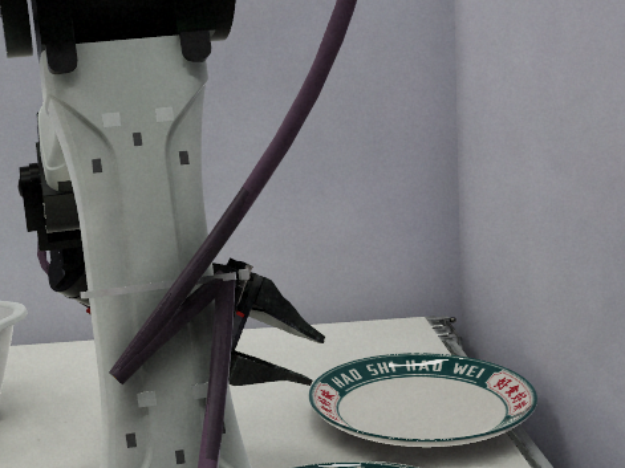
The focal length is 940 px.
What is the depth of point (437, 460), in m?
0.780
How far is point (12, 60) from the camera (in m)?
1.090
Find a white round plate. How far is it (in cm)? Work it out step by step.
Pixel: (478, 394)
Opposite edges: (309, 399), (537, 399)
Apparent size = 537 − 309 = 228 px
Actual size ≈ 19.9 cm
Distance from the camera = focal length × actual size / apparent size = 940 × 19.9 / 228 = 82.0 cm
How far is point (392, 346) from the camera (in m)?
1.048
